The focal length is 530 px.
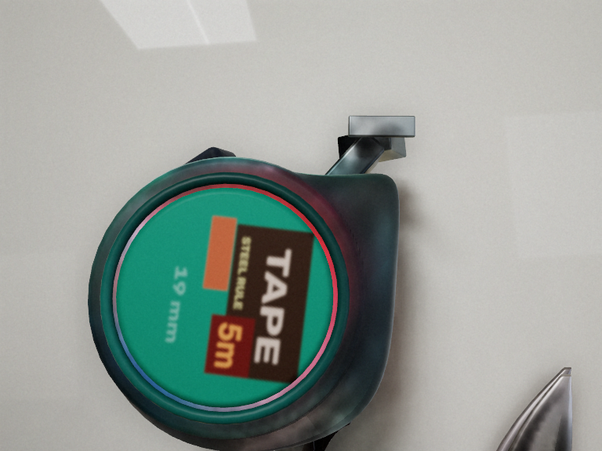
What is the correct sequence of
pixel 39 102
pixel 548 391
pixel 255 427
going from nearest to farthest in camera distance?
pixel 255 427 < pixel 548 391 < pixel 39 102

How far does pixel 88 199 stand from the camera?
15.6 centimetres

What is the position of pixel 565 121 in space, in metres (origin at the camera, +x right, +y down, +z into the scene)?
(0.077, -0.030, 0.154)

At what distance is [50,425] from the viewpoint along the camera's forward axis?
0.15 metres

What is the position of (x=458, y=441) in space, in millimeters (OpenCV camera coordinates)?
(44, 60, 146)

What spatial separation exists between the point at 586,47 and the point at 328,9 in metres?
0.08

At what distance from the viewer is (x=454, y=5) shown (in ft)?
0.52

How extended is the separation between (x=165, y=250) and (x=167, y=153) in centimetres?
5.5

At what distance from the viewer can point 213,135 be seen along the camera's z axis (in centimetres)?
15.7

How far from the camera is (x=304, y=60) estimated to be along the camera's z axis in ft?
0.52

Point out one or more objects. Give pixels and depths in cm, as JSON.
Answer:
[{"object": "tape measure", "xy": [230, 343], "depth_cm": 10.7}]

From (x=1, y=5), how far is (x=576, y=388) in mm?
204

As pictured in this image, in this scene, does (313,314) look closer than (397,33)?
Yes

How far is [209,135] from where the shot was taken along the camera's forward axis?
15.7 cm

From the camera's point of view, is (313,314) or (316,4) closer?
(313,314)

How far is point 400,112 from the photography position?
15.6 centimetres

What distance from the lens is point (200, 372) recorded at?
0.11 meters

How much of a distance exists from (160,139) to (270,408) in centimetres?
8.8
